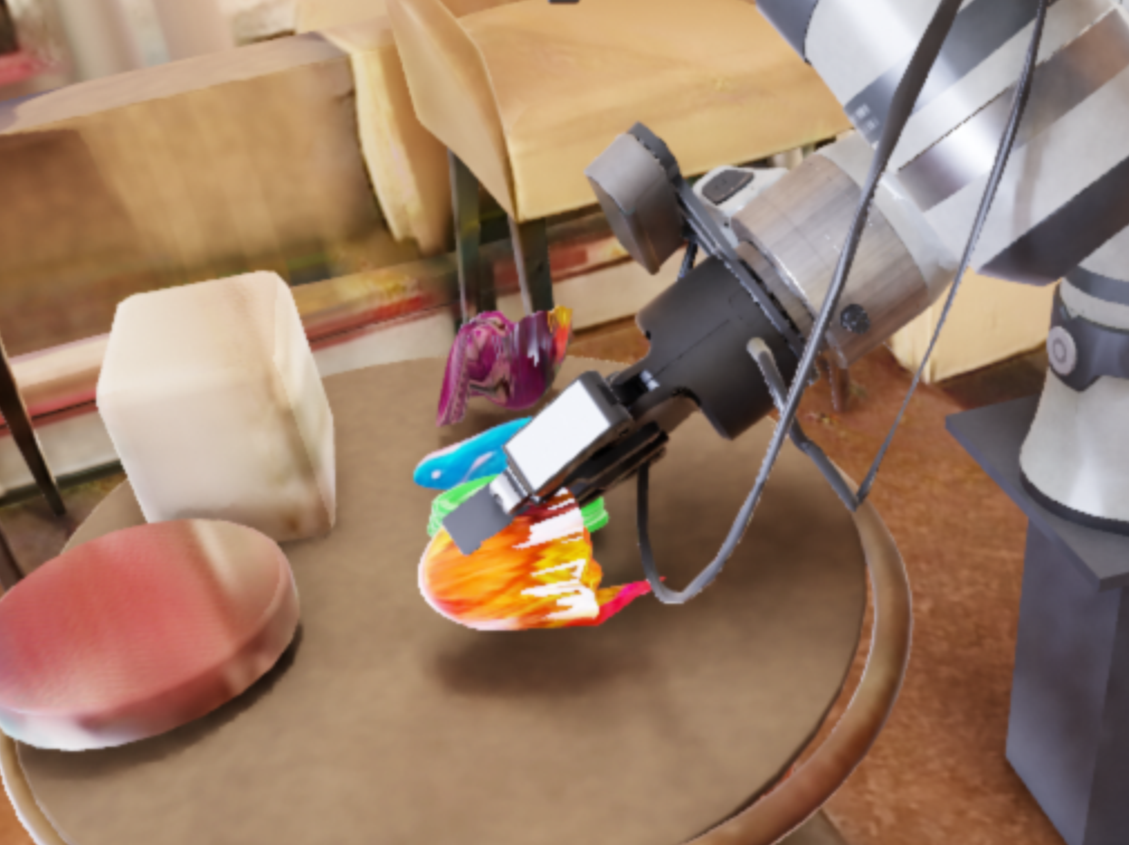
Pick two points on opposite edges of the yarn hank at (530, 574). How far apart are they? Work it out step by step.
Physical span ~ 5.4 cm
Edges: (513, 521), (548, 627)
Span in the image = sqrt((548 - 513)**2 + (627 - 521)**2) = 112 px
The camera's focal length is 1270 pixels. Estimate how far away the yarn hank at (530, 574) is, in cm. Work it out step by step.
Distance = focal length * physical span / span in the image = 1270 * 5.4 / 112 = 61.2 cm
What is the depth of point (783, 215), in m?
0.55
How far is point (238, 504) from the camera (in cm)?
70.1
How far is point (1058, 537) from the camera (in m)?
0.90
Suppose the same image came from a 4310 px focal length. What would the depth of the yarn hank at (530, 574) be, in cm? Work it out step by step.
Distance = focal length * physical span / span in the image = 4310 * 5.4 / 112 = 207.8 cm
